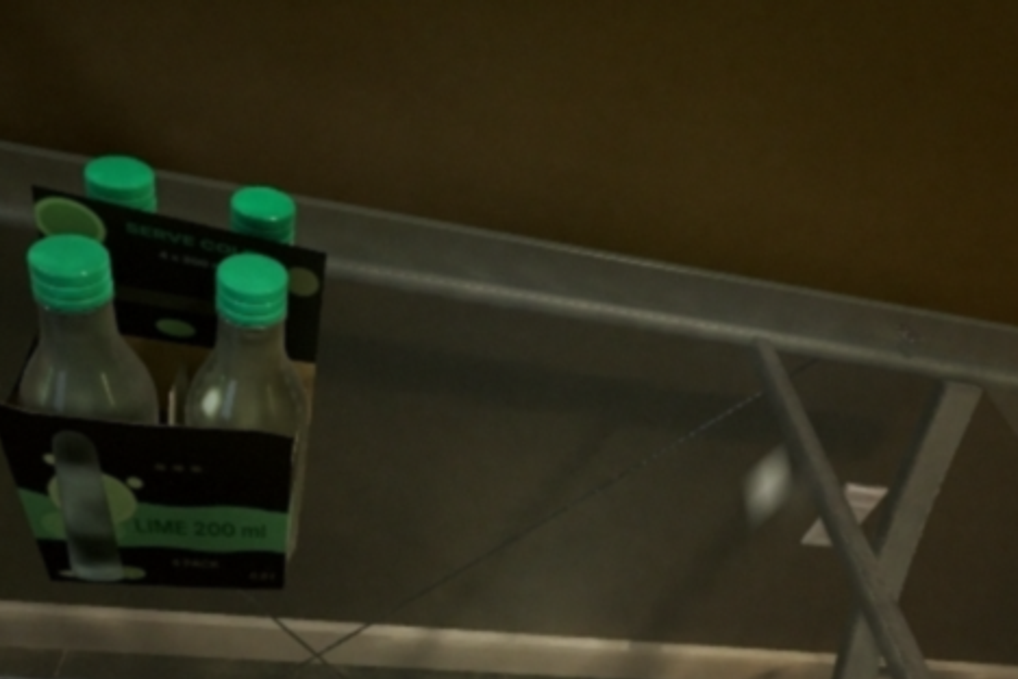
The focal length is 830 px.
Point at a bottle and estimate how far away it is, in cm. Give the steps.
Location: (251, 299)
Edge pixels: (187, 396), (308, 409)
Size in the image = √((308 − 187)² + (409 − 396)²) = 122 px
True size ≈ 4.8 cm
Distance from the camera = focal length × true size ÷ size in the image = 830 × 4.8 ÷ 122 = 32.7 cm
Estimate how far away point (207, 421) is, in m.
0.33
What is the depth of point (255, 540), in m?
0.37
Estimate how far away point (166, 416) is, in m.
0.39
